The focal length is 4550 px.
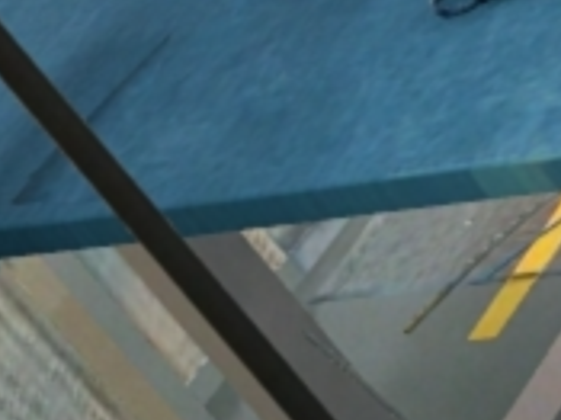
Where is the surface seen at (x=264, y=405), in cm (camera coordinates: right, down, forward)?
(-1.4, 17.1, 397.3)

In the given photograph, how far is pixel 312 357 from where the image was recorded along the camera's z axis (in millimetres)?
3977

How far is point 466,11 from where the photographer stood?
3.11m

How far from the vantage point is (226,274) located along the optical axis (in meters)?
3.92

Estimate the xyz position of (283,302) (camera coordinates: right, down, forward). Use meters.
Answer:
(0.003, 0.081, 3.962)

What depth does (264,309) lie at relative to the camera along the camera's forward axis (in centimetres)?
394.7

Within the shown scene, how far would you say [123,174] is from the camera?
2.22m

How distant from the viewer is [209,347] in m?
3.95

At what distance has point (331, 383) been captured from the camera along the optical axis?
3.99 metres

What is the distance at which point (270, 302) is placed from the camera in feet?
12.97

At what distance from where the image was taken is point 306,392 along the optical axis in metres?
2.28
